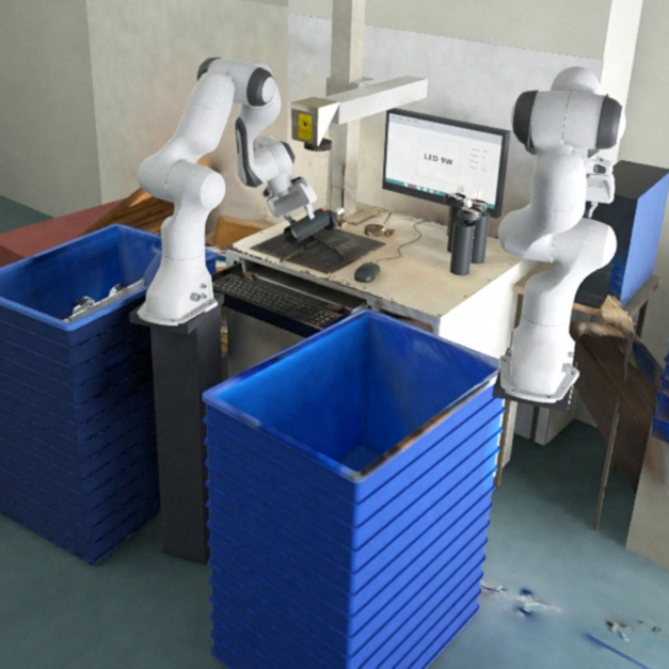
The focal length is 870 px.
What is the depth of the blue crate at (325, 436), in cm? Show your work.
True size ≈ 74.8 cm
Edges: (208, 488), (494, 488)
Apparent size = 494 - 208 = 286 px
Depth = focal length * true size / apparent size = 870 * 74.8 / 286 = 227.5 cm
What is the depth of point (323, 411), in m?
2.365
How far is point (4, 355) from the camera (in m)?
2.473
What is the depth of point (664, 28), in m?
2.780
